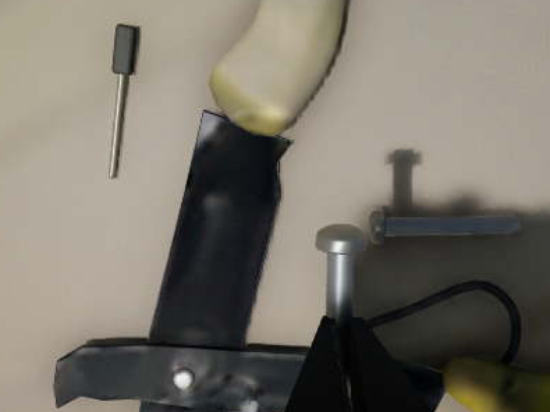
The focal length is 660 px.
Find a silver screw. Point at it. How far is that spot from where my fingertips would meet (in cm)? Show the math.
Where the fingertips would meet: at (339, 316), depth ≈ 9.9 cm
Silver screw: at (415, 226), depth ≈ 13.7 cm
Forward = object depth − fingertip depth = 13.7 − 9.9 = 3.8 cm
Right of the fingertips ≈ 1.8 cm
Down from the fingertips ≈ -1.5 cm
Straight-line distance = √(forward² + right² + down²) = √(3.8² + 1.8² + (-1.5)²) = 4.5 cm
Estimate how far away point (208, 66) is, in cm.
13.4
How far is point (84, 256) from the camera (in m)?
0.143
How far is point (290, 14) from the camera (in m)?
0.125
